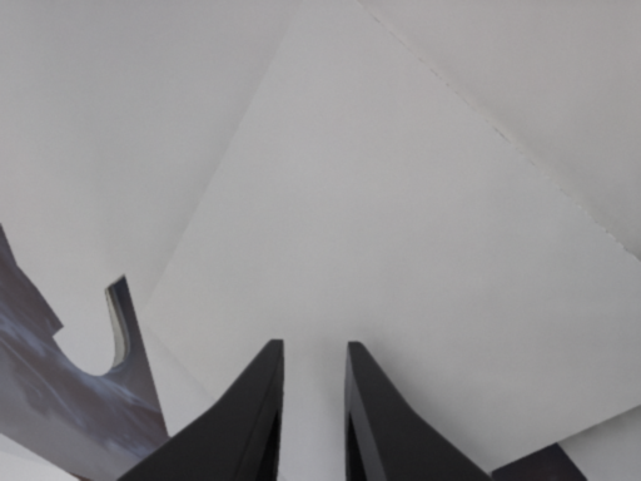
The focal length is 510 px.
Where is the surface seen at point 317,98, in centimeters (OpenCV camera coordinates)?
(-0.1, -2.7, 9.8)

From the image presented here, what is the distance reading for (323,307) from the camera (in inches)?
4.71

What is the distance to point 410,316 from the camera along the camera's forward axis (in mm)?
107

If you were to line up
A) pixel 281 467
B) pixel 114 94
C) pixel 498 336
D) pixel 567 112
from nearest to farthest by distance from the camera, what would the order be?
pixel 567 112 < pixel 498 336 < pixel 114 94 < pixel 281 467

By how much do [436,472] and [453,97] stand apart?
0.186ft

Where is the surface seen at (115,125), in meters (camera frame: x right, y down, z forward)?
(-0.054, -0.030, 0.135)

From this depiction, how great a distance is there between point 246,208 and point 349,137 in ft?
0.113

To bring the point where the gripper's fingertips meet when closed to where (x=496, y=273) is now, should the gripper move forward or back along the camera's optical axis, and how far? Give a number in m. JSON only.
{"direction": "back", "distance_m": 0.021}

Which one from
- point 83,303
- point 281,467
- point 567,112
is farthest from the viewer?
point 83,303

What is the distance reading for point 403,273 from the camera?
104mm

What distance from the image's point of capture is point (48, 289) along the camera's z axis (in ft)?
0.645

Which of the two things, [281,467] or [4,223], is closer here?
[281,467]

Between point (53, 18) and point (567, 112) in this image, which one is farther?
point (53, 18)

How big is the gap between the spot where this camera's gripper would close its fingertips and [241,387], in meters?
0.033

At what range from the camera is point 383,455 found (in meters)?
0.064

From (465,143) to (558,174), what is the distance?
0.051ft

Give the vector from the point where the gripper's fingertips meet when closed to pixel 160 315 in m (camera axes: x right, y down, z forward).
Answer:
(-0.048, -0.004, 0.044)

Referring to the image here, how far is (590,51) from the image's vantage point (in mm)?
73

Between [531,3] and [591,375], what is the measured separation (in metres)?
0.063

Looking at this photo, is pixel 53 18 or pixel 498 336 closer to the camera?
pixel 498 336

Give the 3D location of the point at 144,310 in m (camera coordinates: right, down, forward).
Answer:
(-0.055, 0.022, 0.161)

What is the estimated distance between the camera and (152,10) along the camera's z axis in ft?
0.369

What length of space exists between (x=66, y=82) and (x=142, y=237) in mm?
46

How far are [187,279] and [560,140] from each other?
0.102 m

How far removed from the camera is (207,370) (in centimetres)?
15.6

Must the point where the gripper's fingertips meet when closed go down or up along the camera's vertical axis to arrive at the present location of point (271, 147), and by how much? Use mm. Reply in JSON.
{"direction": "up", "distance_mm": 47}

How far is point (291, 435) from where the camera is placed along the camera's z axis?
0.480 ft
